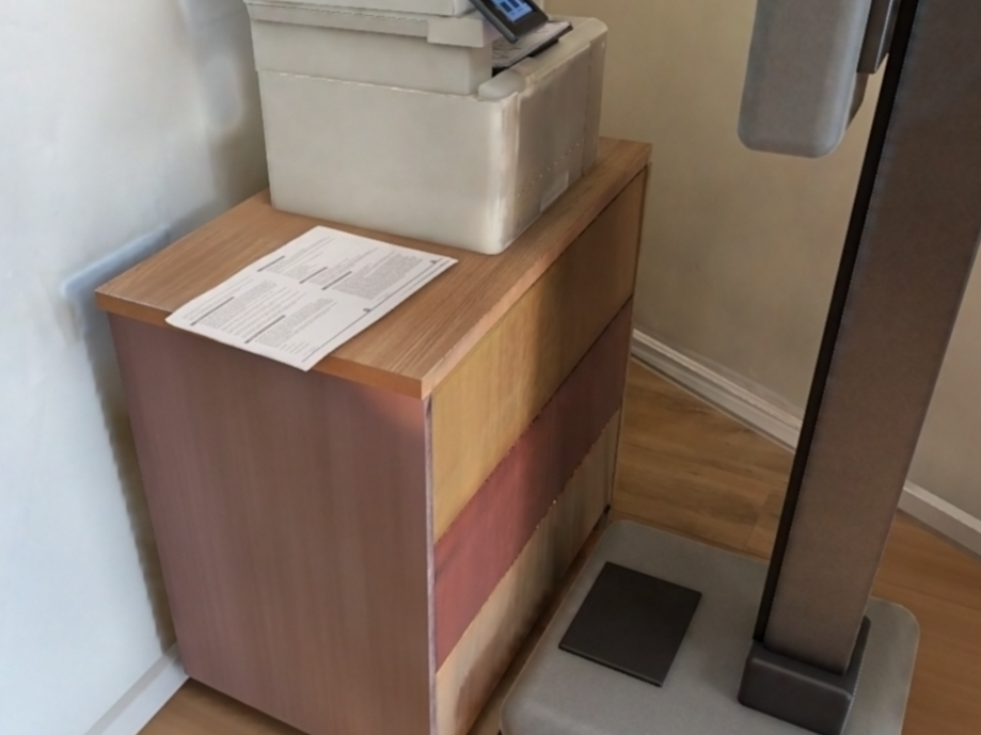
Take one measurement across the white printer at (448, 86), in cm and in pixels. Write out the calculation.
Real span ≈ 47.4 cm
Edges: (259, 79), (601, 92)
Apparent span = sqrt((601 - 259)^2 + (92 - 79)^2) = 342 px
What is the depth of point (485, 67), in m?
1.184
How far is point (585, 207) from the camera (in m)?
1.356
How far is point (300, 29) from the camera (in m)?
1.238
